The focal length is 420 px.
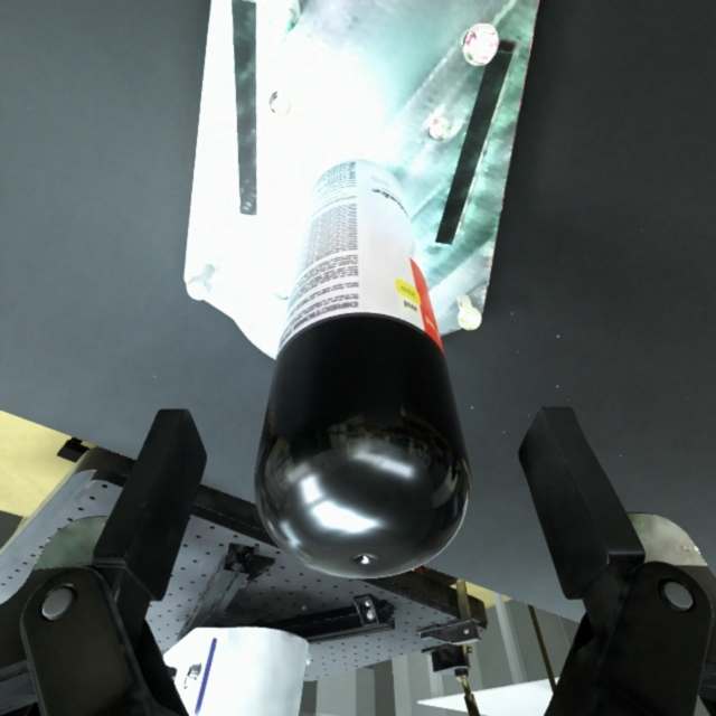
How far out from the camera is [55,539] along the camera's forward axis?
8.1 cm

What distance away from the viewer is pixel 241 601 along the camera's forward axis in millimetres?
612

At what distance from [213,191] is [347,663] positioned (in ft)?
3.02

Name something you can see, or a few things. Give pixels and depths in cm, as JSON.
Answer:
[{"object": "cylindrical container", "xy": [337, 269], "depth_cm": 13.0}, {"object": "black lid", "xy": [376, 401], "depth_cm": 8.8}]

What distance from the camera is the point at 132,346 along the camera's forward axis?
0.32m

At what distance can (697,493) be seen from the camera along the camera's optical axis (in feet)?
1.54

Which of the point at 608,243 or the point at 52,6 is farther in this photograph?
the point at 608,243

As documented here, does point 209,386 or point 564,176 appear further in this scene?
point 209,386

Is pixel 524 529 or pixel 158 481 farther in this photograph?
pixel 524 529

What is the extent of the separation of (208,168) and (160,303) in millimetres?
116

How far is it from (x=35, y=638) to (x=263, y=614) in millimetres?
689

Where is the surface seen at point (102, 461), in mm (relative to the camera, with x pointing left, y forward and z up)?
(257, 424, -104)

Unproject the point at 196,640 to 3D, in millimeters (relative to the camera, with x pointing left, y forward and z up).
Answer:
(209, 547, -366)

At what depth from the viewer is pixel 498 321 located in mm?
308

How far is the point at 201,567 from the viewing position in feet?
1.76

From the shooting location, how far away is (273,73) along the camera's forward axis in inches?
7.44

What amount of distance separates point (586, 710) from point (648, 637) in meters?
0.01

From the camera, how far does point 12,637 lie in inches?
2.71
